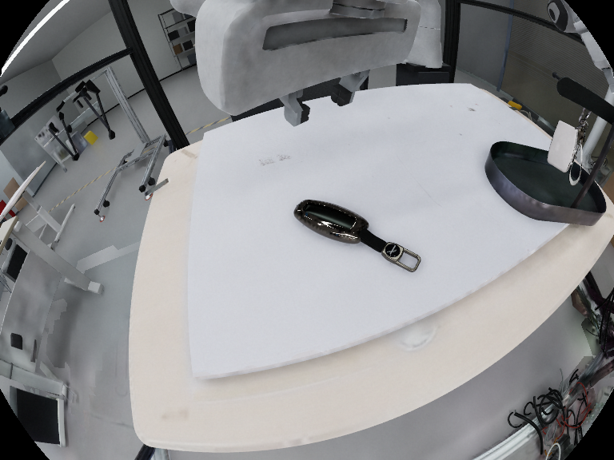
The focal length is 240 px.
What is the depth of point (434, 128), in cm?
37.5
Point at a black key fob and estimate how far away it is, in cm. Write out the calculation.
Pixel: (326, 218)
Opposite edges: (296, 206), (420, 257)
Span in the image = √((420 - 296)² + (257 - 206)²) = 134 px
True span ≈ 15.1 cm
Distance from the camera = focal length · true span / span in the image = 240 · 15.1 / 134 = 27.0 cm
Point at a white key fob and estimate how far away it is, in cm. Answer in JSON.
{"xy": [565, 154], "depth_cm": 17.4}
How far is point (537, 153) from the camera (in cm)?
28.0
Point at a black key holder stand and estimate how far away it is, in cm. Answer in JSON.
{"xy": [521, 176], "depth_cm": 27.4}
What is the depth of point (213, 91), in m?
0.114
